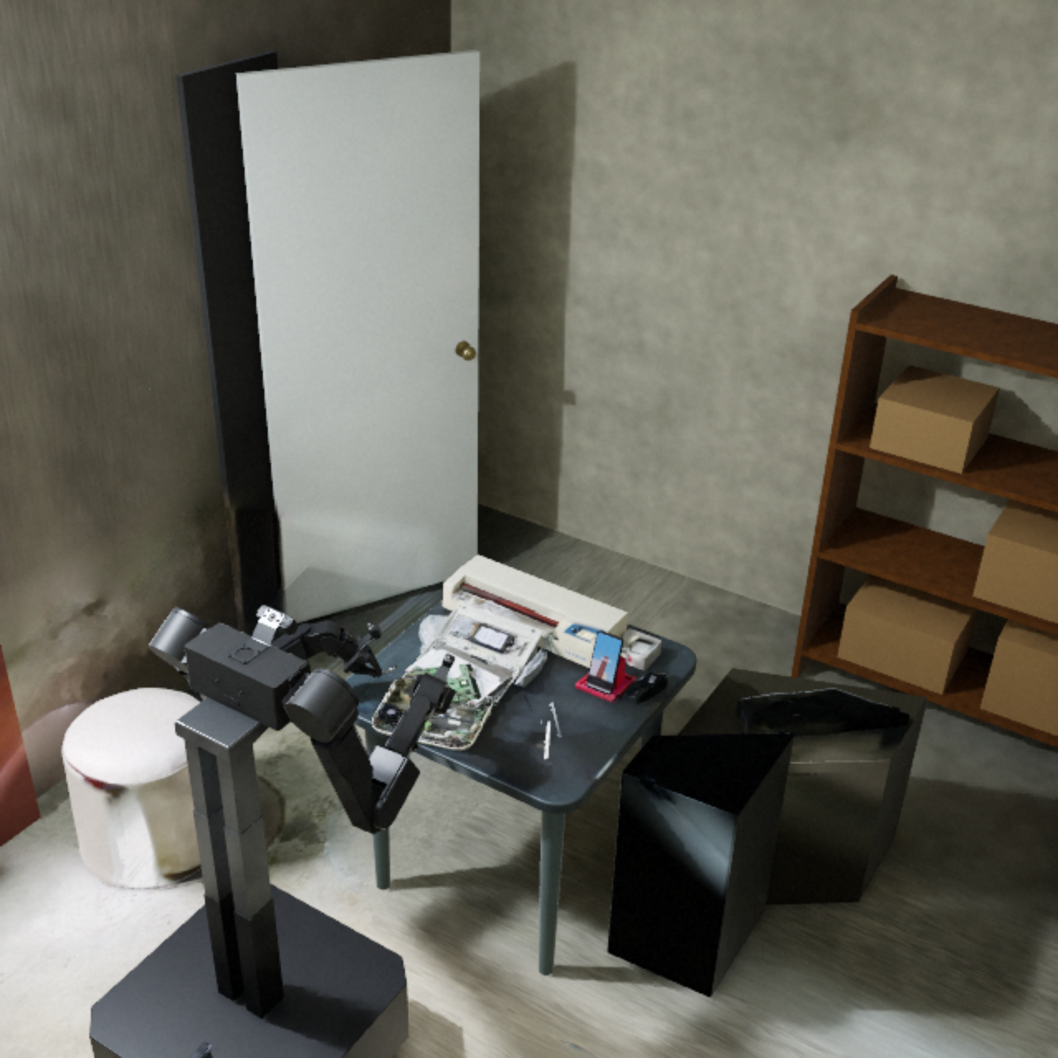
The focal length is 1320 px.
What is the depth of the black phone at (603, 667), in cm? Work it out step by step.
Physical size ~ 16.5 cm
Opposite edges: (598, 690), (611, 633)
Size in the image = sqrt((611 - 598)**2 + (690 - 633)**2) = 58 px
Distance from the camera = focal length * physical size / size in the image = 1320 * 16.5 / 58 = 375.5 cm
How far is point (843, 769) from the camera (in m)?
3.616
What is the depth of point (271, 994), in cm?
322.2
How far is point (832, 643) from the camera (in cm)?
476.6
